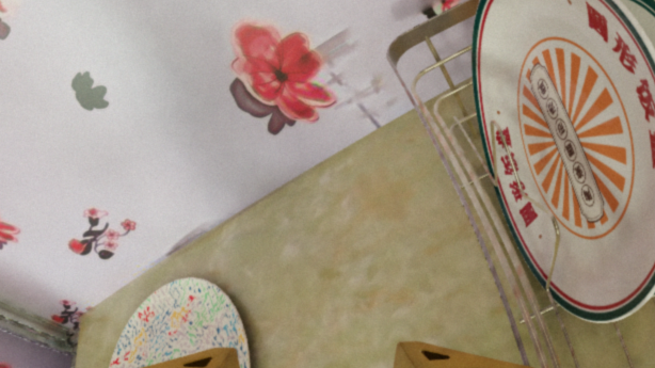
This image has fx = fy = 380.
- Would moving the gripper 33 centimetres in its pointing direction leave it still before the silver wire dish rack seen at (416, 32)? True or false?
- false
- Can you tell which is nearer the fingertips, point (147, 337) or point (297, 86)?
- point (297, 86)
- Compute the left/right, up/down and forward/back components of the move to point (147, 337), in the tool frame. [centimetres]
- left: 19.8 centimetres, then down: 22.9 centimetres, then forward: 25.1 centimetres
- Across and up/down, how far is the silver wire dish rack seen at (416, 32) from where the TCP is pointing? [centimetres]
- right: 7.3 centimetres, then up: 9.6 centimetres
